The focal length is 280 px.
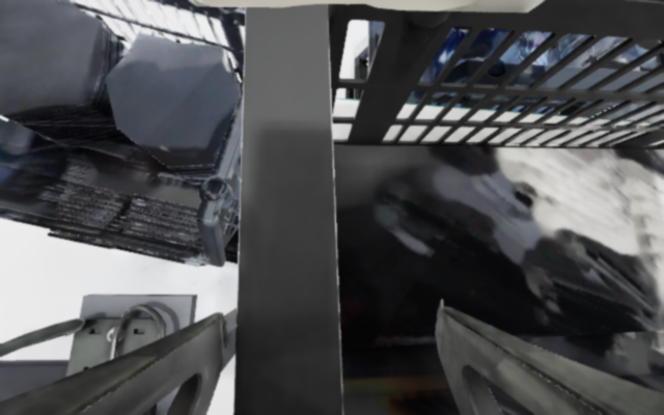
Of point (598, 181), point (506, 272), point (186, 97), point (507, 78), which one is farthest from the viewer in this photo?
point (186, 97)

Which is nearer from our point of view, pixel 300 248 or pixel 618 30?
pixel 300 248

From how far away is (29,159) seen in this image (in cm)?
45.6

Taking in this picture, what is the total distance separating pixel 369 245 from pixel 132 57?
442 millimetres

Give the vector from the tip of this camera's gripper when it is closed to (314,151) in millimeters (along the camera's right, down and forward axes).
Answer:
(-6, -60, 4)

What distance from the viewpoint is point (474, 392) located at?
0.249 ft

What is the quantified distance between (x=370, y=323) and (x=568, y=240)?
0.733ft

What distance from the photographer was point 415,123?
0.251 meters

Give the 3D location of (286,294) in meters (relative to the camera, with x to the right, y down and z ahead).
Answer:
(-0.014, 0.028, 0.088)

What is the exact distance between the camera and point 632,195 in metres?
0.303

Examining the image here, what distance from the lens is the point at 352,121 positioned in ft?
0.802

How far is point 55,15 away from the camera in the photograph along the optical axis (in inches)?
15.90

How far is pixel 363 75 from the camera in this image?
0.906 metres

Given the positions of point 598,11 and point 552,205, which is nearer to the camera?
point 598,11

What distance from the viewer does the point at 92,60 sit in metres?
0.394

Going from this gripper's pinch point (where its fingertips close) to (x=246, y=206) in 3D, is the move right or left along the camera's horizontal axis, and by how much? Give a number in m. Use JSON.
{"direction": "left", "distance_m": 0.029}

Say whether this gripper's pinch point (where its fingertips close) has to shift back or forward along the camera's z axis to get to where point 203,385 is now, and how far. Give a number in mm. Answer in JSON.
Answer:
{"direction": "back", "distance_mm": 18}

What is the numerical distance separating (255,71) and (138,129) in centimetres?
38.1

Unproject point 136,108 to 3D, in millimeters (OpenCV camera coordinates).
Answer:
(-279, -141, 394)

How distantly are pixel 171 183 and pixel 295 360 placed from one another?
0.474 m

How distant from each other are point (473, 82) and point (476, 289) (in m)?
0.187

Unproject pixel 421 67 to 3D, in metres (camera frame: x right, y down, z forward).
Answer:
(0.058, -0.090, 0.178)

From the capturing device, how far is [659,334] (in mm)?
284

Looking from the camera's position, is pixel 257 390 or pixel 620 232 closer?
pixel 257 390

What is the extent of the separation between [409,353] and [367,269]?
87mm

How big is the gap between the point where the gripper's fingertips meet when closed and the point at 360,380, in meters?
0.195

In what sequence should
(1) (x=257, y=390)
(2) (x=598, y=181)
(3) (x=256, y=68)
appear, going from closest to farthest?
(1) (x=257, y=390), (3) (x=256, y=68), (2) (x=598, y=181)
